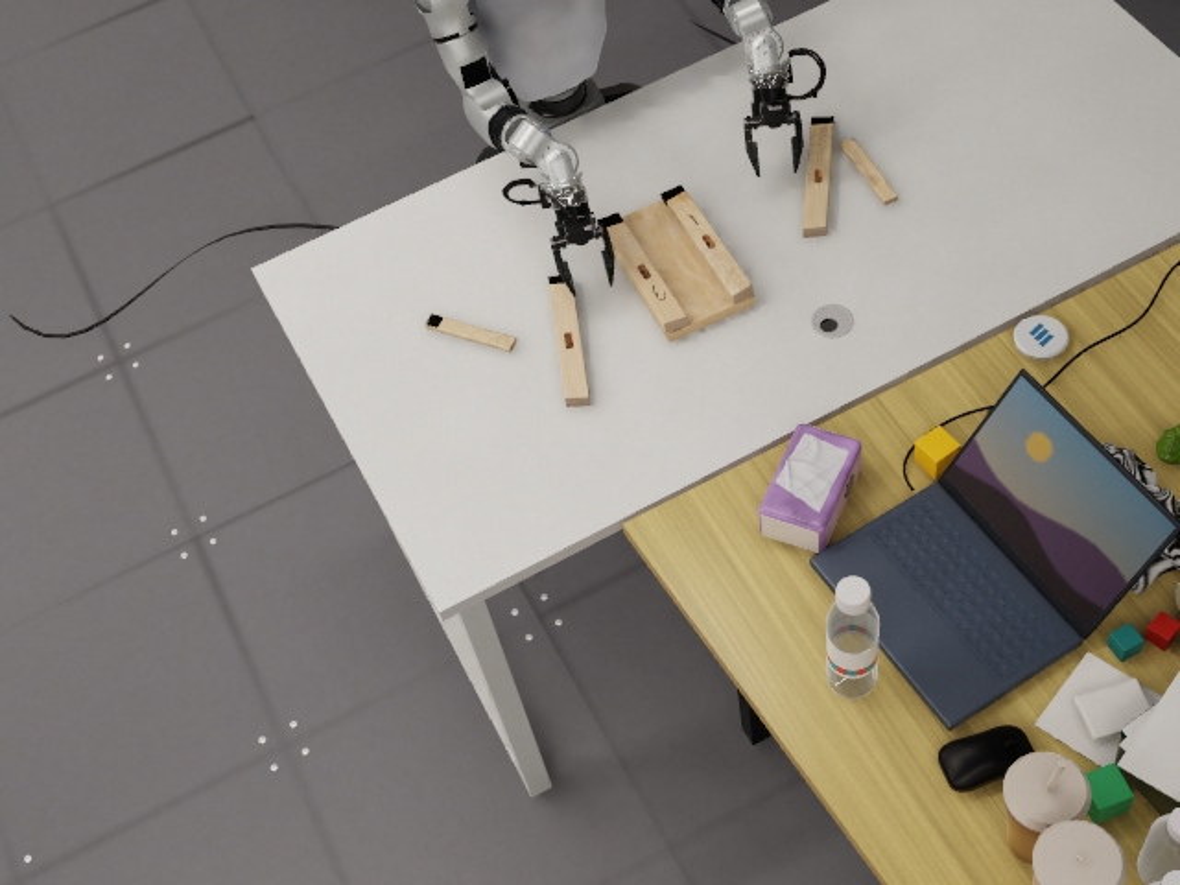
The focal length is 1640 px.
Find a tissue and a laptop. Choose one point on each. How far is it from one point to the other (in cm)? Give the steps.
Tissue: pixel (802, 480), depth ~ 210.5 cm
Laptop: pixel (983, 530), depth ~ 209.2 cm
Offset in the image plane ~ 23.7 cm
Depth offset = 210.5 - 209.2 = 1.3 cm
Straight-line distance = sqrt(offset in the image plane**2 + depth offset**2) = sqrt(23.7**2 + 1.3**2) = 23.7 cm
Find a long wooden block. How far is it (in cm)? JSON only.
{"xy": [568, 336], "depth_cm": 235.6}
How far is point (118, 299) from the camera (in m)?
3.532
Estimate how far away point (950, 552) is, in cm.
207.8
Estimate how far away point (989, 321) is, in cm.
229.3
